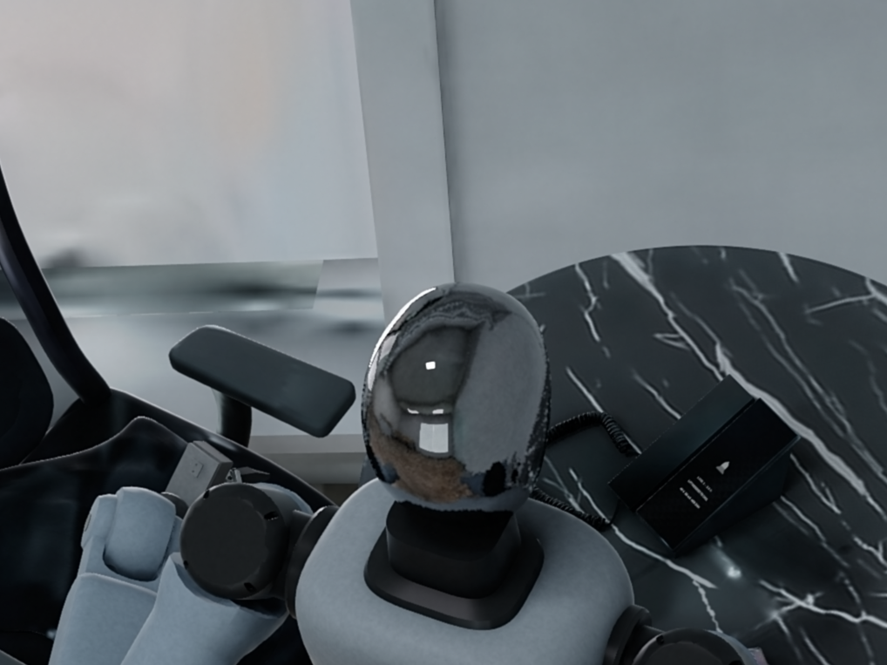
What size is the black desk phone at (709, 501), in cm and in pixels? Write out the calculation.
Real span ~ 19.5 cm
Opposite edges: (662, 545), (791, 427)
Apparent span = sqrt((791 - 662)**2 + (545 - 427)**2) = 175 px
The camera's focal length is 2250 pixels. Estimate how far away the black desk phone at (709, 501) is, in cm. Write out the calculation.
Depth = focal length * real span / apparent span = 2250 * 19.5 / 175 = 250.7 cm
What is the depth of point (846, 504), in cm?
257.3
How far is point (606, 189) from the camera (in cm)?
309.3
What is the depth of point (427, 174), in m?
3.074
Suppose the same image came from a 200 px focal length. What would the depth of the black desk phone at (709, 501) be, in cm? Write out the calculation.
Depth = focal length * real span / apparent span = 200 * 19.5 / 175 = 22.3 cm
